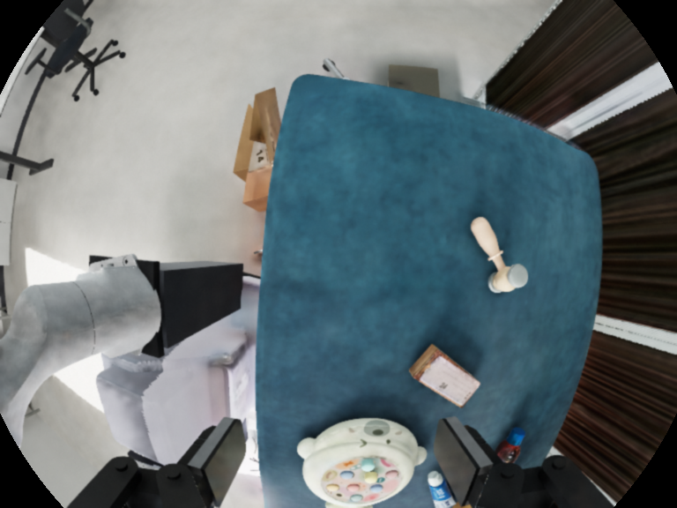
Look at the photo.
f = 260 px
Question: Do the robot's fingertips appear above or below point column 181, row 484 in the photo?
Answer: The robot's fingertips appear above point column 181, row 484 in the photo.

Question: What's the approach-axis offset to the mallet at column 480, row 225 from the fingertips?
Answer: 236 millimetres in the pointing direction.

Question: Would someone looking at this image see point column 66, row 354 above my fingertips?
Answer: Yes.

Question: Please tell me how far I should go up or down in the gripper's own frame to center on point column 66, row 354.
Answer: Move 36 millimetres down.

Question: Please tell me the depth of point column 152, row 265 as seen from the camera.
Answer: I'd say 350 millimetres.

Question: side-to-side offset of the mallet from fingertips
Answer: Should be 208 millimetres to the right.

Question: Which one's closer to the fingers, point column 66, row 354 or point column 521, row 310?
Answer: closer: point column 66, row 354

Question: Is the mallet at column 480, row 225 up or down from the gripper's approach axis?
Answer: Move up.

